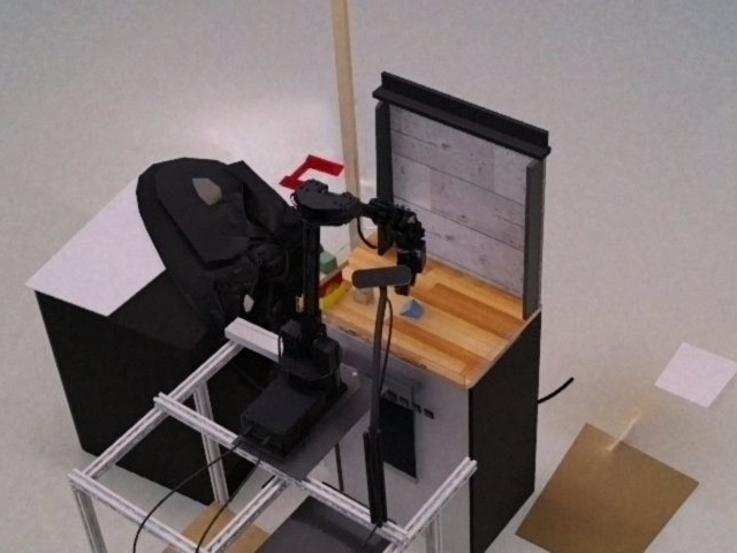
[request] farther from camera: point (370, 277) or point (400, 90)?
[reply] My answer is point (400, 90).
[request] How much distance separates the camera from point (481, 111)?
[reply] Roughly 2.30 meters.
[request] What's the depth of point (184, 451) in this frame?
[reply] Somewhere near 2.79 meters.
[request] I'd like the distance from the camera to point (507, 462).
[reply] Point (507, 462) sits about 2.67 meters away.
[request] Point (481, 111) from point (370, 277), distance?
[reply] Best guess: 0.43 meters.
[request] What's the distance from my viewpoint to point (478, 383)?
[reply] The depth is 2.40 meters.
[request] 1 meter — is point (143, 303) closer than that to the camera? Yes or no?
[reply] No.
